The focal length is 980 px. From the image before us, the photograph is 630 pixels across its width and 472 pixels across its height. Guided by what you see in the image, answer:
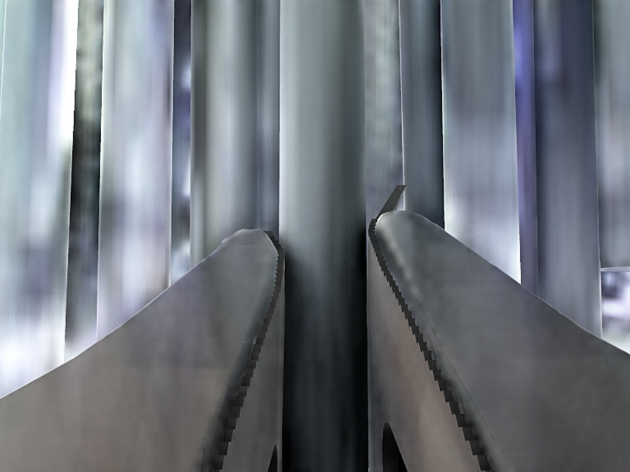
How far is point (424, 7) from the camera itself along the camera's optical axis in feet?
0.322

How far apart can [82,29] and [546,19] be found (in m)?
0.048

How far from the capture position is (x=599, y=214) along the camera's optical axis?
98 mm

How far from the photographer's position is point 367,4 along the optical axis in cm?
10.4

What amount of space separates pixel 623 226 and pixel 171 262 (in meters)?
0.045

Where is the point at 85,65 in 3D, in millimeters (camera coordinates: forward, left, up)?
(102, 24, 18)

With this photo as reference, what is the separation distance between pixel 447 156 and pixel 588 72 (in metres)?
0.018

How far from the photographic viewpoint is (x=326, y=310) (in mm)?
73

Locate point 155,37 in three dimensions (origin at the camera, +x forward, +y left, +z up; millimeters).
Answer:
(97, 16, 20)

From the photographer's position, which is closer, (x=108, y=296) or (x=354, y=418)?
(x=354, y=418)

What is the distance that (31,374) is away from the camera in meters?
0.090

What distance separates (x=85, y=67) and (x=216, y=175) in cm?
2.0

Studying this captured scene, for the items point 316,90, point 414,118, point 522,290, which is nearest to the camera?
point 522,290

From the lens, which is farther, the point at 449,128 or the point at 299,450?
the point at 449,128

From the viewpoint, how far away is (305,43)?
0.077 metres

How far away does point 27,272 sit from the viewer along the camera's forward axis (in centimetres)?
9.1

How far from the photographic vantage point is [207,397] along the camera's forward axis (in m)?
0.041
